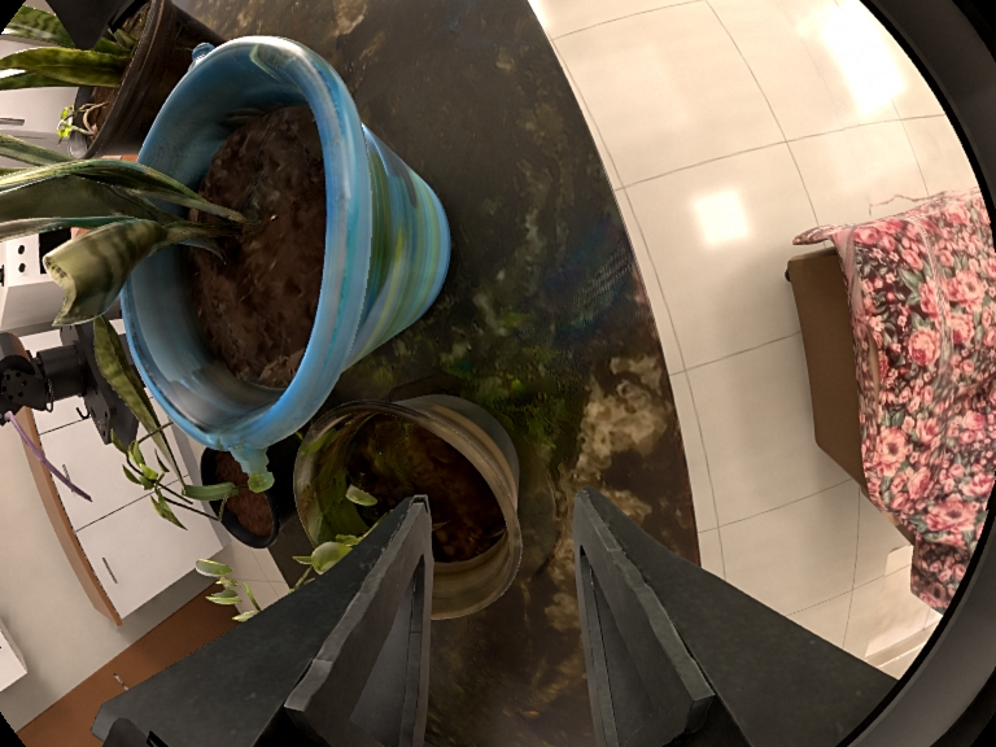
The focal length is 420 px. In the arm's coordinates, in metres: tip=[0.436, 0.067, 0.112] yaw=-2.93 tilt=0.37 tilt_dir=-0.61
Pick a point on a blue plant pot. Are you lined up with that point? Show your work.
Blue plant pot: pixel (223, 317)
Where the gripper would land: (561, 389)
Offset right in the image ≈ -0.128 m
Offset up in the image ≈ 0.052 m
Image right, in the arm's axes = (cos(yaw), sin(yaw)) = (cos(-2.93), sin(-2.93)) = (-0.978, -0.210)
Image up, in the arm's axes = (-sin(yaw), cos(yaw)) = (0.210, -0.978)
Move = offset right × image right + offset up × image up = -0.128 × (-0.978, -0.210) + 0.052 × (0.210, -0.978) = (0.136, -0.024) m
Goal = tip + move = (0.436, 0.067) + (0.136, -0.024) = (0.572, 0.043) m
Length of the move = √(0.136² + (-0.024)²) = 0.138 m
Lined up (within 0.02 m)? 0.138 ≥ 0.02, so no
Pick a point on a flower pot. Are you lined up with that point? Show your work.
Flower pot: pixel (240, 505)
Where the gripper would land: (561, 389)
Offset right in the image ≈ -0.212 m
Offset up in the image ≈ -0.076 m
Image right, in the arm's axes = (cos(yaw), sin(yaw)) = (cos(-2.93), sin(-2.93)) = (-0.978, -0.210)
Image up, in the arm's axes = (-sin(yaw), cos(yaw)) = (0.210, -0.978)
Move = offset right × image right + offset up × image up = -0.212 × (-0.978, -0.210) + (-0.076) × (0.210, -0.978) = (0.191, 0.119) m
Goal = tip + move = (0.436, 0.067) + (0.191, 0.119) = (0.627, 0.186) m
Length of the move = √(0.191² + 0.119²) = 0.225 m
Lined up (within 0.02 m)? 0.225 ≥ 0.02, so no
